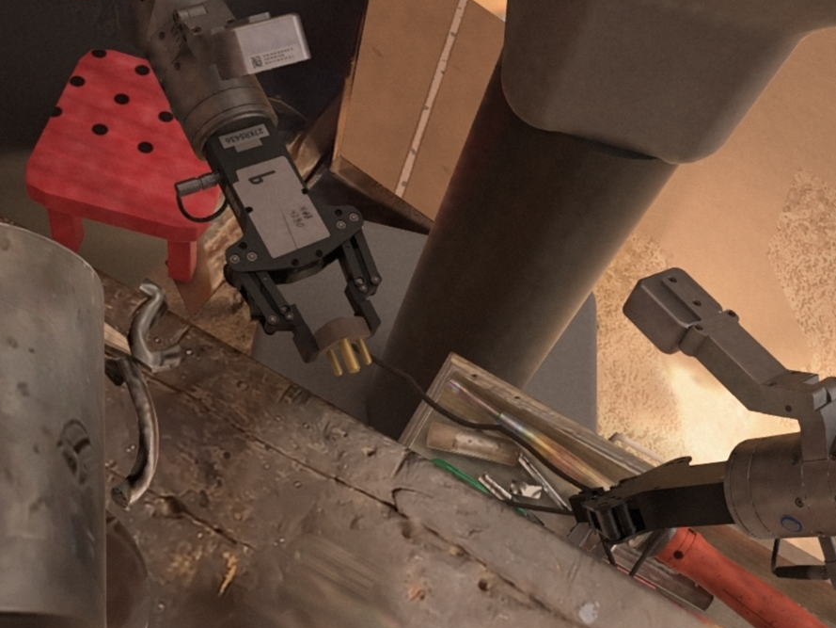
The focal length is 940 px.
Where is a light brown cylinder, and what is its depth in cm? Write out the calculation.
Pixel: (483, 444)
Edge pixels: (428, 433), (519, 454)
Span in pixels = sqrt((519 - 428)**2 + (454 - 433)**2) = 93 px
True span ~ 7.2 cm
Depth = focal length * true span / span in pixels = 940 * 7.2 / 93 = 72.8 cm
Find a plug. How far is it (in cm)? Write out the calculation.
Pixel: (334, 334)
Edge pixels: (337, 317), (350, 372)
Span in pixels = sqrt((350 - 337)**2 + (372 - 317)**2) = 57 px
True span ~ 3.3 cm
Depth = focal length * true span / span in pixels = 940 * 3.3 / 57 = 54.4 cm
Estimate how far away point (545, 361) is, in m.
1.306
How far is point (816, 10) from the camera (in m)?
0.558
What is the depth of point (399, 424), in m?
1.114
